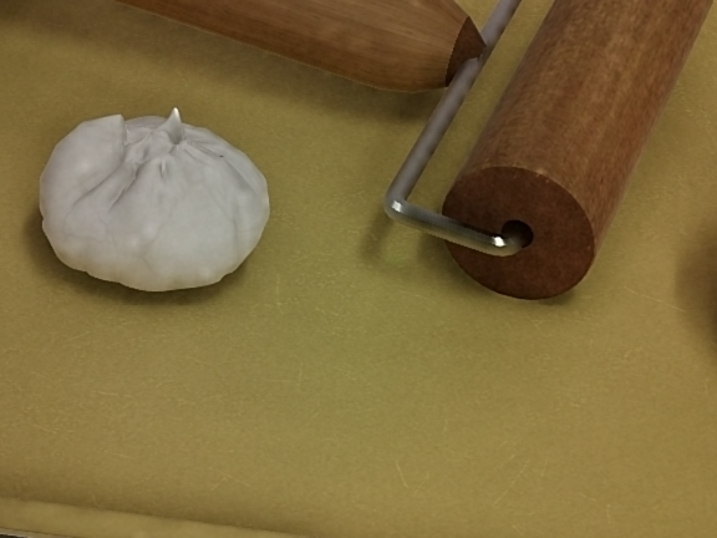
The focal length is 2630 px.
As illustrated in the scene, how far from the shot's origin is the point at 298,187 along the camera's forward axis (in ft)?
1.699

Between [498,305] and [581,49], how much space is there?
0.182 feet

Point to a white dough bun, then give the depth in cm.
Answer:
(152,222), 47.1 cm

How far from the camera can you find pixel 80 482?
1.459ft

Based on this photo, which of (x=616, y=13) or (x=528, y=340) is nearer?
(x=528, y=340)

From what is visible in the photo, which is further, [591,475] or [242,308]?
[242,308]

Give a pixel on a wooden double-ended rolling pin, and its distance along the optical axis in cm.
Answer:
(537, 219), 48.2 cm

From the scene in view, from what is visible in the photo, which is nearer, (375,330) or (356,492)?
(356,492)

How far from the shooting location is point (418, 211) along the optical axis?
19.01 inches

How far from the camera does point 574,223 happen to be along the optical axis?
479 millimetres

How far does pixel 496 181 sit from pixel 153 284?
0.065 m

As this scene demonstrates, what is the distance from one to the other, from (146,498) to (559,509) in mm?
70

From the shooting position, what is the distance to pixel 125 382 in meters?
0.466

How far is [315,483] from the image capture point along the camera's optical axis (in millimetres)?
448

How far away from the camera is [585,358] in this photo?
0.481 metres

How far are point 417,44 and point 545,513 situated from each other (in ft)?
0.377

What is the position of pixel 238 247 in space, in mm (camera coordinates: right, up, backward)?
(-22, 4, -479)

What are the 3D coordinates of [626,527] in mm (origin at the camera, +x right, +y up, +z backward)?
(45, -44, -445)

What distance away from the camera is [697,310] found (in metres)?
0.495
